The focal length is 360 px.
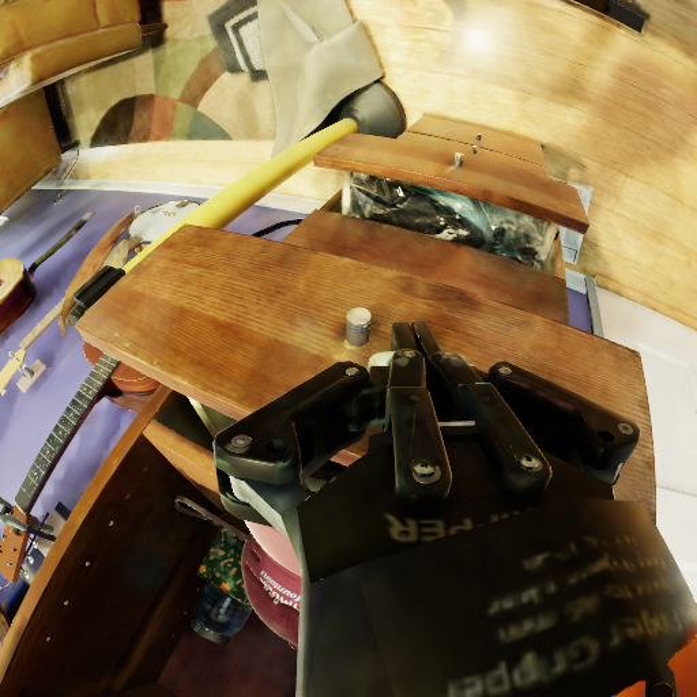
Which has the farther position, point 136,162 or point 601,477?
point 136,162

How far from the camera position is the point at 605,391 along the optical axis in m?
0.161

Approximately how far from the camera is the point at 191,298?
0.202 m

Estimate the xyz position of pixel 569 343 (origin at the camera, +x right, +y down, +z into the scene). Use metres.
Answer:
(0.129, -0.003, 0.183)

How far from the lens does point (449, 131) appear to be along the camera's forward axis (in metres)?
0.787

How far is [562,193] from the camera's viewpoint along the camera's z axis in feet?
1.259

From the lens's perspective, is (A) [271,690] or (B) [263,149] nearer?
(A) [271,690]

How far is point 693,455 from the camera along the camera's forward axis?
649mm

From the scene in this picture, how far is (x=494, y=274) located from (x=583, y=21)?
2.955 ft

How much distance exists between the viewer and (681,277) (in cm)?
87.2

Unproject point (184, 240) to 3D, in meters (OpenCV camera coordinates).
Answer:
(-0.123, -0.081, 0.244)

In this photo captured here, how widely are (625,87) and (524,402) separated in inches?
44.08

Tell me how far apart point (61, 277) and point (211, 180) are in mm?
770

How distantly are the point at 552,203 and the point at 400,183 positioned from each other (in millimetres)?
192

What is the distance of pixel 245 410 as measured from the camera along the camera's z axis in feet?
0.508

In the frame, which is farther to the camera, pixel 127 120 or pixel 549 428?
pixel 127 120

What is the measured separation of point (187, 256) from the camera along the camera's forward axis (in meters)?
0.230

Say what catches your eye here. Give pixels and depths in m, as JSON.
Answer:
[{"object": "drawer", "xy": [447, 125], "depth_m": 0.823}, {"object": "dark jar", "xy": [215, 614], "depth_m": 0.351}]
